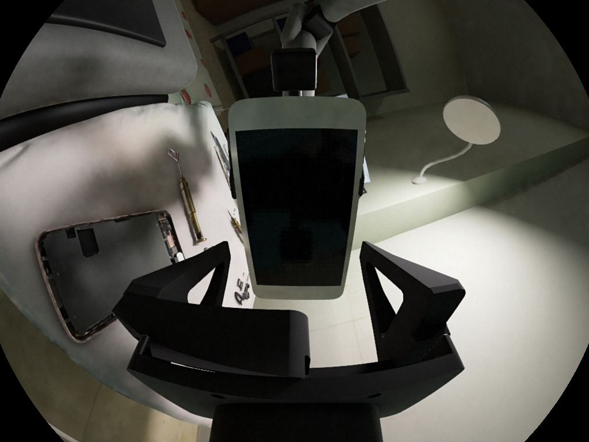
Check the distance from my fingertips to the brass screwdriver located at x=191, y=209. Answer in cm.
approximately 18.3cm

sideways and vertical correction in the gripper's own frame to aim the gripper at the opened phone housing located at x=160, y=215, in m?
left 0.149m, then down 0.014m

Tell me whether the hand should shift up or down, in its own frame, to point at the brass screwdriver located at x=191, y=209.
down

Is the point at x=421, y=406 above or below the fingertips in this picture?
below

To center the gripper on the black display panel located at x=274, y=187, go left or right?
left

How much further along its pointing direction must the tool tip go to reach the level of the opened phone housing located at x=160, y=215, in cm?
approximately 7.3cm

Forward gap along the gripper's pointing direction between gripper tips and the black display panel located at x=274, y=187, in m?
approximately 0.009m

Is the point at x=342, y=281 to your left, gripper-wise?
no

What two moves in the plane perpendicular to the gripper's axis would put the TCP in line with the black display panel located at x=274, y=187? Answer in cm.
left 1.3cm, then up 3.9cm

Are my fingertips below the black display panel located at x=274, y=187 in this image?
yes

